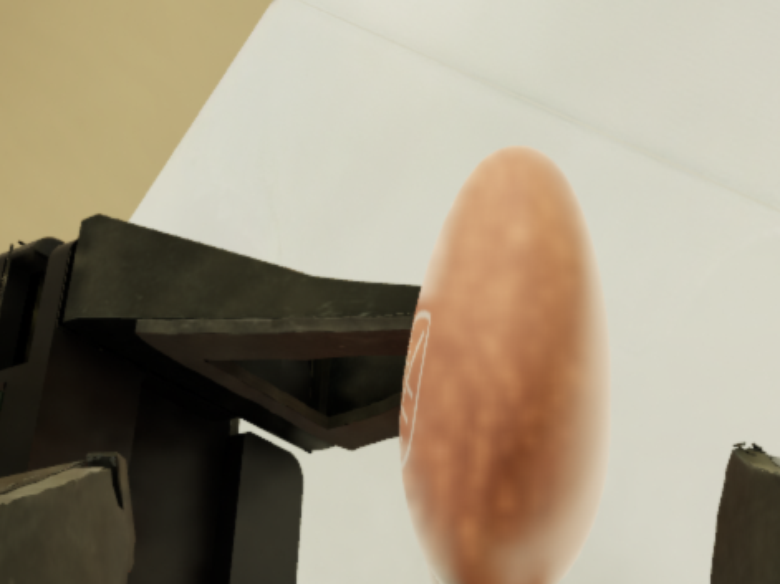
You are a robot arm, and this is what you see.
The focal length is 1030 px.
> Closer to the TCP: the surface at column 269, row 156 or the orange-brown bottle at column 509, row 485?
The orange-brown bottle at column 509, row 485
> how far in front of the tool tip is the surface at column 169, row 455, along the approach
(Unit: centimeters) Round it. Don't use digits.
Nine centimetres
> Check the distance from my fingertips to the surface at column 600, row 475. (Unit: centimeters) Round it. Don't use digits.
Three centimetres
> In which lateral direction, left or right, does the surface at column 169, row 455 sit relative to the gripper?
Left
